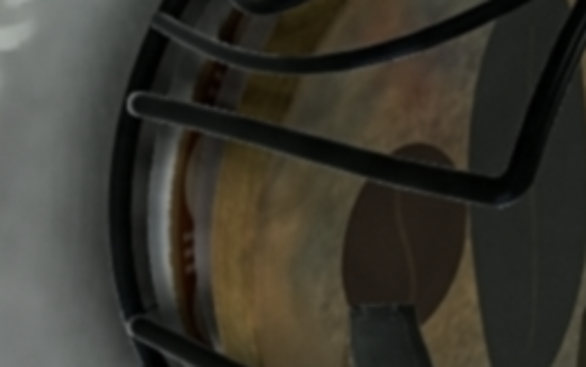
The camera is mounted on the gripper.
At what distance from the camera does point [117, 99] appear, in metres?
Roughly 0.235 metres.
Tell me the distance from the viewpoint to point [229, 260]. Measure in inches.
Roughly 8.4 inches from the viewpoint.
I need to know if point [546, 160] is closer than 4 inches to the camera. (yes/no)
No.
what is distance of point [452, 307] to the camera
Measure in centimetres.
24.0 centimetres.
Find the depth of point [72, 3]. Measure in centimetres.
22.5 centimetres or so.
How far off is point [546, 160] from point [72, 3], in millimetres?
roughly 79 millimetres
